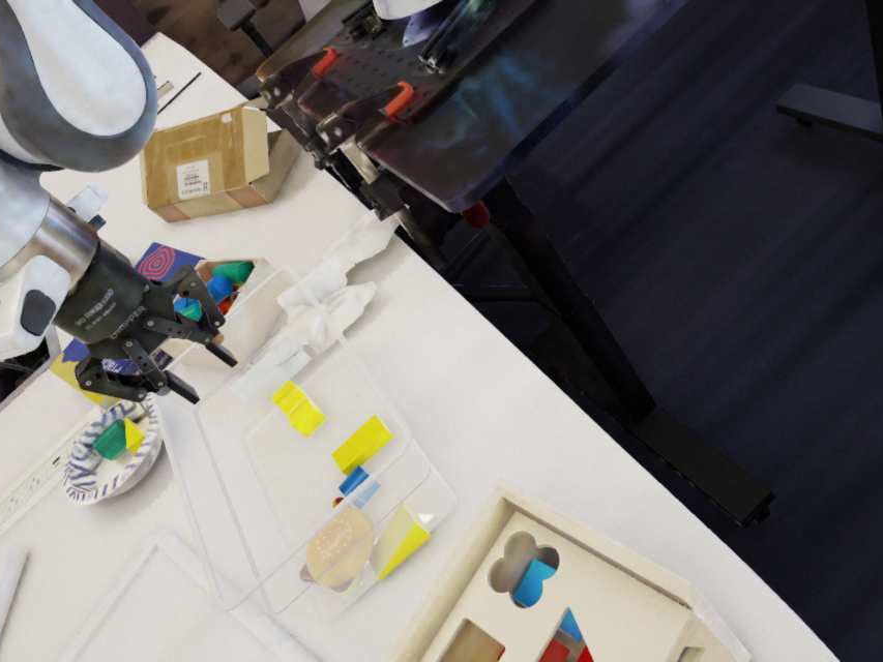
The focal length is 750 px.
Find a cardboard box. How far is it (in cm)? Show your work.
Location: (203, 168)
Endpoints: (205, 115), (233, 211)
Size in pixels = sqrt((233 - 205)**2 + (211 - 115)**2) = 100 px
True size ~ 15.1 cm
Depth = focal length * true size / size in pixels = 750 * 15.1 / 100 = 113.2 cm
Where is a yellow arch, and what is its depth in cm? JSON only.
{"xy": [311, 417], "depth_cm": 79.1}
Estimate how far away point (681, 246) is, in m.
1.71
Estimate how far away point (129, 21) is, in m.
1.99
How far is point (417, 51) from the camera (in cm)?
84.9
